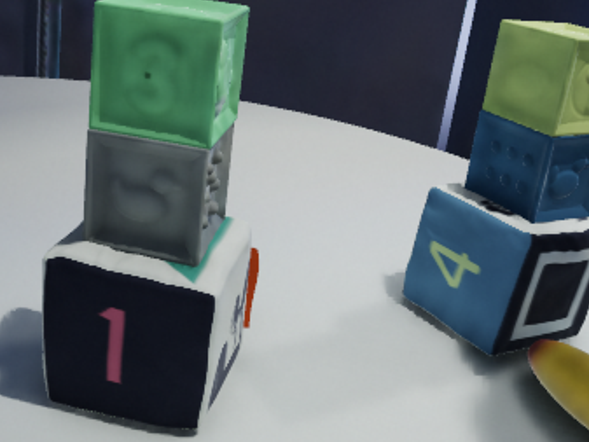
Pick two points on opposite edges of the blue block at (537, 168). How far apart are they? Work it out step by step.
Real size ≈ 5.0 cm
Endpoints: (528, 221), (543, 134)
Size in the image = sqrt((543 - 528)^2 + (221 - 134)^2) = 88 px
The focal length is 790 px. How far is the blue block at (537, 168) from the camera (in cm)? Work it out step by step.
Distance = focal length * real size / size in the image = 790 * 5.0 / 88 = 44.9 cm
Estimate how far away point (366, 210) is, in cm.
64.9
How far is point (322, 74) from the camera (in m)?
1.791
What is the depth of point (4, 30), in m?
1.132
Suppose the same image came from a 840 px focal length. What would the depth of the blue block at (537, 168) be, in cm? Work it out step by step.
Distance = focal length * real size / size in the image = 840 * 5.0 / 88 = 47.7 cm
